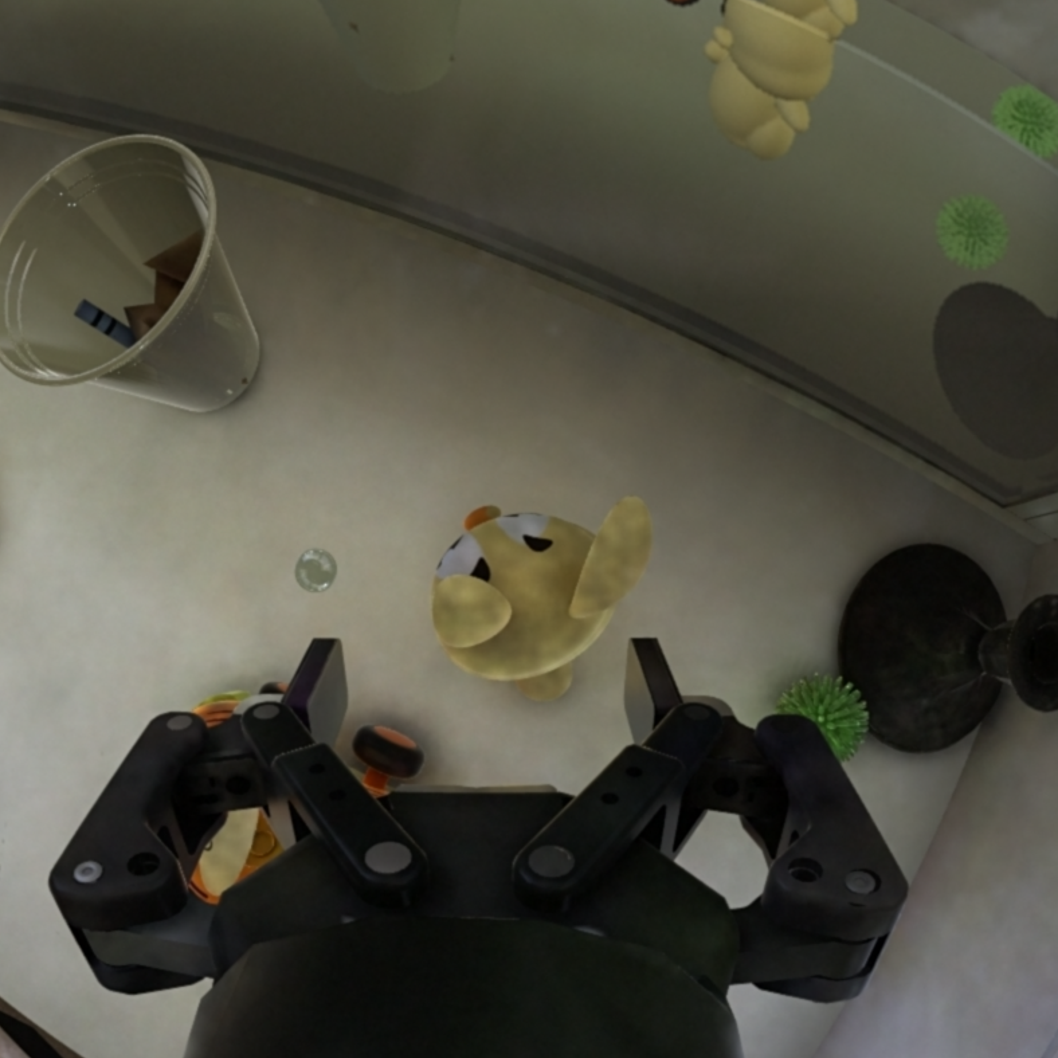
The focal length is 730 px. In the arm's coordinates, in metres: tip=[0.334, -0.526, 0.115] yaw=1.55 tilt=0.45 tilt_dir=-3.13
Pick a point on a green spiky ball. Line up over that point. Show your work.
Green spiky ball: pixel (845, 713)
Going straight down, the gripper lands at: (491, 649)
Offset right in the picture ≈ 0.134 m
Offset up in the picture ≈ -0.028 m
Picture right, in the arm's axes = (cos(yaw), sin(yaw)) = (cos(1.55), sin(1.55)) = (0.021, 1.000)
Picture up, in the arm's axes = (-sin(yaw), cos(yaw)) = (-1.000, 0.021)
Move = offset right * picture right + offset up * picture up = 0.134 * (0.021, 1.000) + (-0.028) * (-1.000, 0.021) = (0.031, 0.133) m
Goal = tip + move = (0.334, -0.526) + (0.031, 0.133) = (0.365, -0.393) m
Distance to move = sqrt(0.031^2 + 0.133^2) = 0.137 m
Lined up before the move (within 0.02 m)? 0.137 >= 0.02, so no
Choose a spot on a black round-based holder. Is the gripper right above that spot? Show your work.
Black round-based holder: pixel (927, 607)
Going straight down, the gripper lands at: (491, 649)
Offset right in the picture ≈ 0.184 m
Offset up in the picture ≈ 0.012 m
Picture right, in the arm's axes = (cos(yaw), sin(yaw)) = (cos(1.55), sin(1.55)) = (0.021, 1.000)
Picture up, in the arm's axes = (-sin(yaw), cos(yaw)) = (-1.000, 0.021)
Move = offset right * picture right + offset up * picture up = 0.184 * (0.021, 1.000) + 0.012 * (-1.000, 0.021) = (-0.008, 0.184) m
Goal = tip + move = (0.334, -0.526) + (-0.008, 0.184) = (0.326, -0.342) m
Distance to move = sqrt((-0.008)^2 + 0.184^2) = 0.184 m
Lined up (within 0.02 m)? 0.184 >= 0.02, so no
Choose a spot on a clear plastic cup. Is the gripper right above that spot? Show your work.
Clear plastic cup: pixel (113, 180)
Going straight down, the gripper lands at: (491, 649)
Offset right in the picture ≈ -0.140 m
Offset up in the picture ≈ 0.166 m
Picture right, in the arm's axes = (cos(yaw), sin(yaw)) = (cos(1.55), sin(1.55)) = (0.021, 1.000)
Picture up, in the arm's axes = (-sin(yaw), cos(yaw)) = (-1.000, 0.021)
Move = offset right * picture right + offset up * picture up = -0.140 * (0.021, 1.000) + 0.166 * (-1.000, 0.021) = (-0.169, -0.137) m
Goal = tip + move = (0.334, -0.526) + (-0.169, -0.137) = (0.165, -0.663) m
Distance to move = sqrt((-0.169)^2 + (-0.137)^2) = 0.218 m
Lined up (within 0.02 m)? 0.218 >= 0.02, so no
